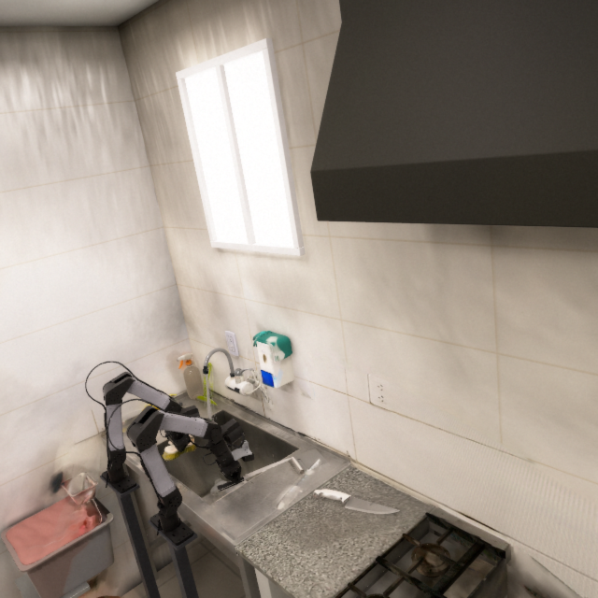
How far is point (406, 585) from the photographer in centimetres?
160.6

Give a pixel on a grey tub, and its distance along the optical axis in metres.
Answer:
(78,570), 2.262 metres

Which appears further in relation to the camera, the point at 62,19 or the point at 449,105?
the point at 62,19

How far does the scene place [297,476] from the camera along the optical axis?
2.070 metres

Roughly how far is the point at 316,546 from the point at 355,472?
15.28 inches

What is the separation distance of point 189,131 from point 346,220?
127.4 cm

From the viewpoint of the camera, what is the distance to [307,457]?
2173 millimetres

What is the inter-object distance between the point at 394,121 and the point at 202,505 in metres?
1.548

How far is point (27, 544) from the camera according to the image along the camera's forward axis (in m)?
2.248

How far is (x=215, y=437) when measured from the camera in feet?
6.217

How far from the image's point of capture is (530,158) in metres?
0.826

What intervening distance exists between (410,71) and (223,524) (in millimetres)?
1544

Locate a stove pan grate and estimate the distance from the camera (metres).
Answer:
[477, 548], 1.595 metres

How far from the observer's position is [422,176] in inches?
38.57

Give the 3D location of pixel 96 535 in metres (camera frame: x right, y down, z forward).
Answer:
(-0.848, 0.993, 2.285)

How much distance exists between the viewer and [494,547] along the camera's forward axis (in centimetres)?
158.9

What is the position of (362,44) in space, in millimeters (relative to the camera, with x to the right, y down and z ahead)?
(132, -532, 1139)

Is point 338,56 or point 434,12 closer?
point 434,12

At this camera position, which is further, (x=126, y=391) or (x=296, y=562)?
(x=126, y=391)
